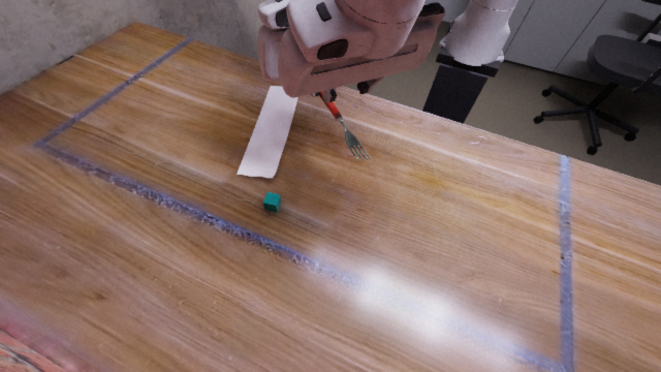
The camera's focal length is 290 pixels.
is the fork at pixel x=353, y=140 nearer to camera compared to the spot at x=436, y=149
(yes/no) yes
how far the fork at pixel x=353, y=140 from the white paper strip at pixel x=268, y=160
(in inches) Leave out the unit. 8.8
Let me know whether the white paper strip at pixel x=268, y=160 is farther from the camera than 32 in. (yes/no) no
